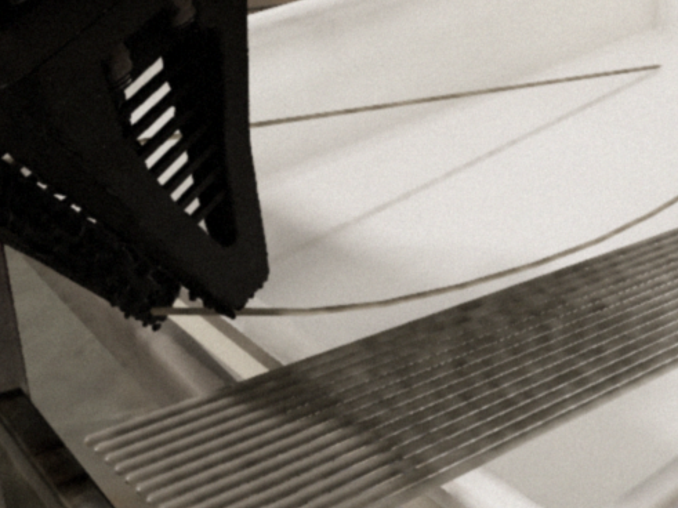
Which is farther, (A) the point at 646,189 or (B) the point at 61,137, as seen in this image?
(A) the point at 646,189

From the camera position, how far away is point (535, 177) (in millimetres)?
466

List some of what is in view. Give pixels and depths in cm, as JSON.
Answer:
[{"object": "skewer", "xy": [588, 243], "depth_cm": 38.8}]

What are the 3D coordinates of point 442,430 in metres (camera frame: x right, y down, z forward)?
(0.022, 0.037, 0.247)

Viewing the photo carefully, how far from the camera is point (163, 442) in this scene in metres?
0.230

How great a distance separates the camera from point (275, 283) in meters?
0.401

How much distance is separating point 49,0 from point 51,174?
0.035 m

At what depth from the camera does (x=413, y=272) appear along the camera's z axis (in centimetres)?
40.7

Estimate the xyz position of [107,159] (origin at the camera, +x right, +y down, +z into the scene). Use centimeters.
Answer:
(-4.4, -1.8, 21.9)

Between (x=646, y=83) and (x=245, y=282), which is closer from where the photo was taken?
(x=245, y=282)

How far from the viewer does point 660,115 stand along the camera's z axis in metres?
0.515

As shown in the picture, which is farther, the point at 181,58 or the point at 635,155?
the point at 635,155

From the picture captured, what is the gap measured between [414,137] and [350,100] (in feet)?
0.115

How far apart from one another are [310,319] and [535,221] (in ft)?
0.344

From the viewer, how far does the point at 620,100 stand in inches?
20.80

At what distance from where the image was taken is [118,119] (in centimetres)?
23.3

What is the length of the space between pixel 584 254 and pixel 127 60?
23.9 centimetres

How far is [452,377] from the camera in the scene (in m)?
0.268
